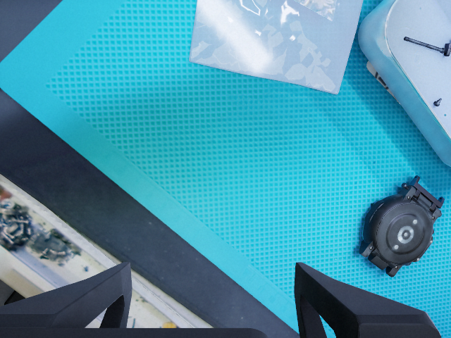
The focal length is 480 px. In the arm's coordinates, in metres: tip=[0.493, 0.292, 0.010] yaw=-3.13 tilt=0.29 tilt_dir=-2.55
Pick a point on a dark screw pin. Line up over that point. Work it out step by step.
Dark screw pin: pixel (428, 45)
Spot straight below the gripper: (179, 214)
Gap right in the image ≈ 0.151 m
Gap up in the image ≈ 0.095 m
Image right, in the arm's axes = (cos(yaw), sin(yaw)) = (cos(-3.13), sin(-3.13)) = (-1.000, -0.012)
Image up, in the arm's axes = (-sin(yaw), cos(yaw)) = (0.012, -1.000)
Move = gap right × image right + gap up × image up = 0.151 × (-1.000, -0.012) + 0.095 × (0.012, -1.000) = (-0.150, -0.097) m
Target = tip + move = (0.493, 0.292) + (-0.150, -0.097) = (0.343, 0.195) m
Distance to move = √((-0.150)² + (-0.097)²) = 0.179 m
Lined up to begin with (within 0.02 m)? 0.179 ≥ 0.02, so no
